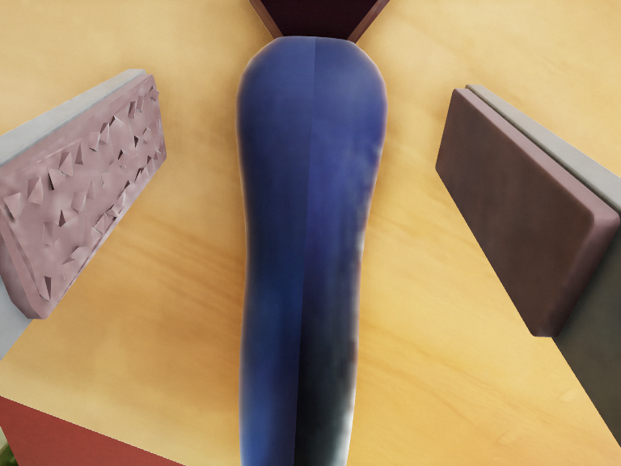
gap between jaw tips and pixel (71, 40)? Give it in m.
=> approx. 0.062 m
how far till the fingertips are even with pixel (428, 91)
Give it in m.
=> approx. 0.016 m
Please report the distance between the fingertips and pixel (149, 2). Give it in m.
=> approx. 0.048 m
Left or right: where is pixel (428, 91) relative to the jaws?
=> right
